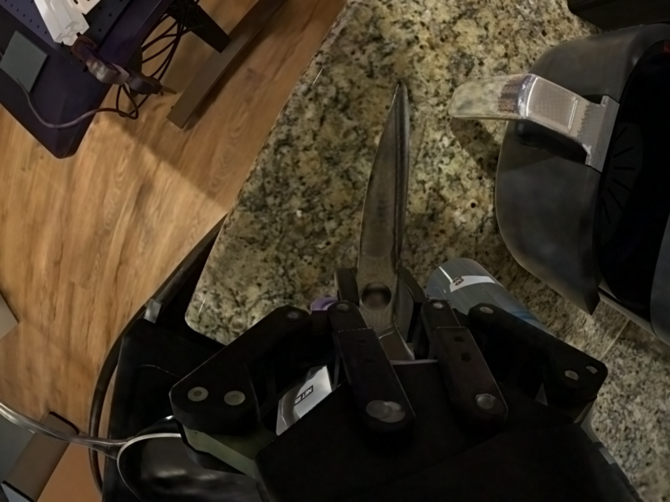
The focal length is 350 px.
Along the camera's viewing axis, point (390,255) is 159 mm out.
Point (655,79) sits 199 mm from the camera.
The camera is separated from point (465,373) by 84 mm.
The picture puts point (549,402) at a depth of 85 mm.
